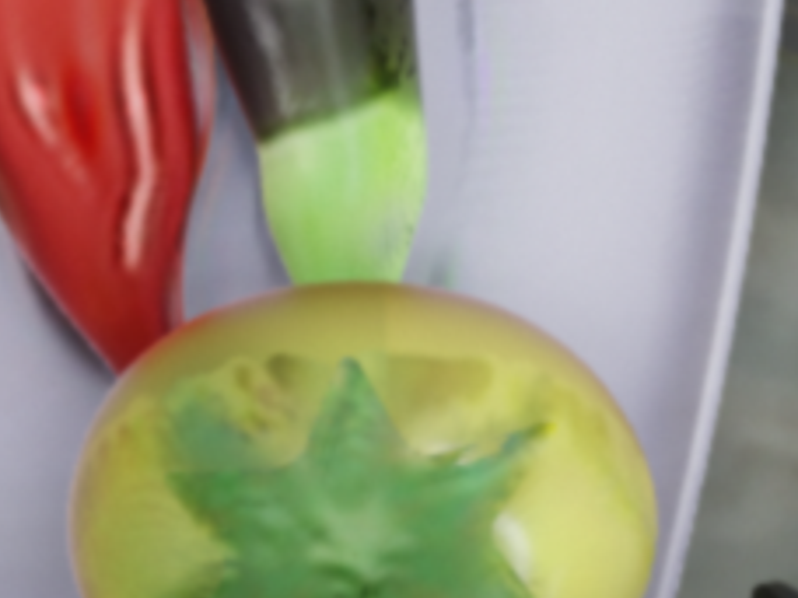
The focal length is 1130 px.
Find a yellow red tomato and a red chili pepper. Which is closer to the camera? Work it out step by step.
Yellow red tomato: pixel (491, 498), depth: about 11.6 cm
Red chili pepper: pixel (117, 113), depth: about 14.4 cm
Compare the depths: 11.6 < 14.4
Closer: yellow red tomato
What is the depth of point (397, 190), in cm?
15.2
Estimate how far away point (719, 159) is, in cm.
17.0
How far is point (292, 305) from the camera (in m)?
0.133
